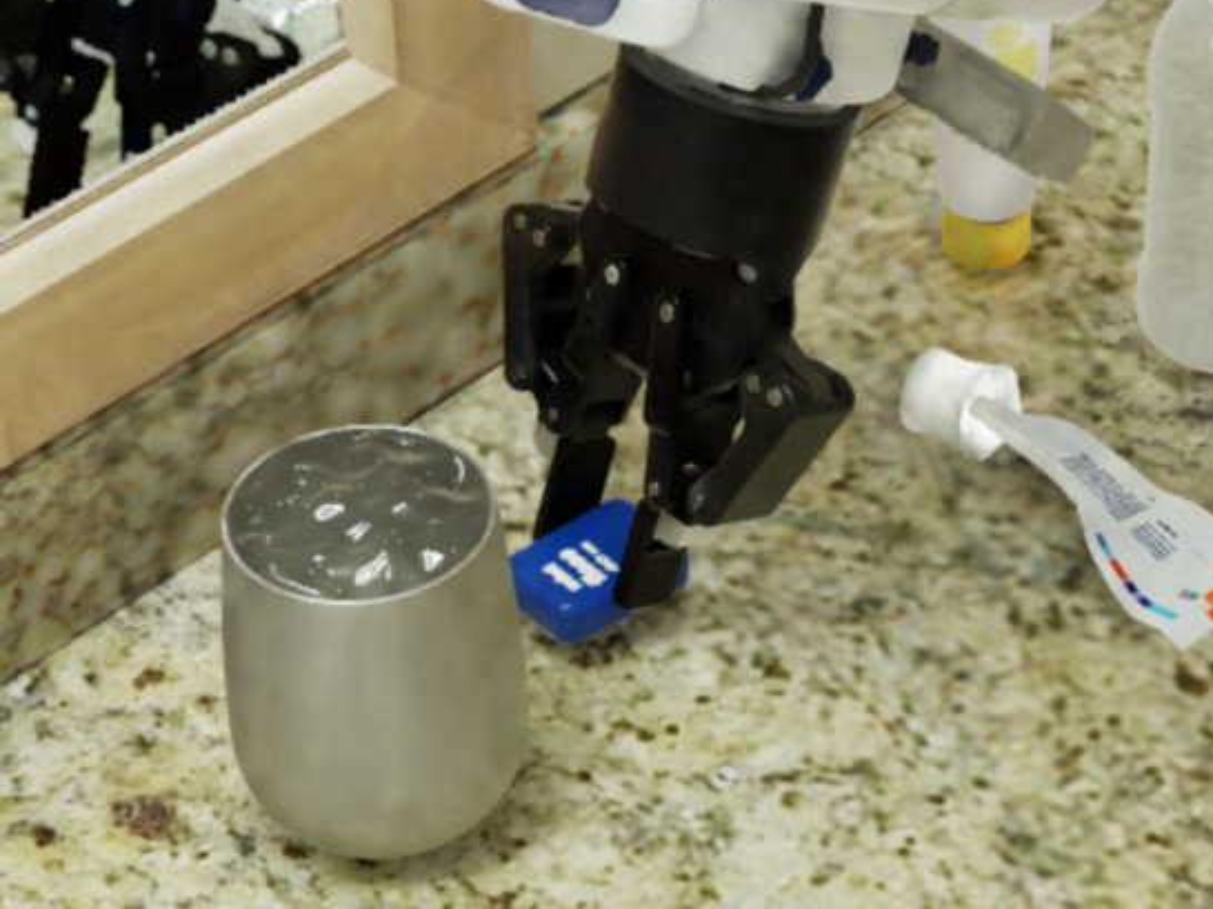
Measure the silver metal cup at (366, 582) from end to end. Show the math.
Physical size ~ 12.7 cm
Endpoints: (352, 424), (392, 857)
Apparent size = sqrt((392 - 352)**2 + (857 - 424)**2) = 435 px
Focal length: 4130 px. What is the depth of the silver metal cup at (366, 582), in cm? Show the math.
Depth = focal length * physical size / apparent size = 4130 * 12.7 / 435 = 120.6 cm
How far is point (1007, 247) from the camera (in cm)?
143.7
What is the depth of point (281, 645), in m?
1.16
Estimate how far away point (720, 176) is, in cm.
120.7
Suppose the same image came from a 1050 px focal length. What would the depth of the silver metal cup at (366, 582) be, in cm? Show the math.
Depth = focal length * physical size / apparent size = 1050 * 12.7 / 435 = 30.7 cm
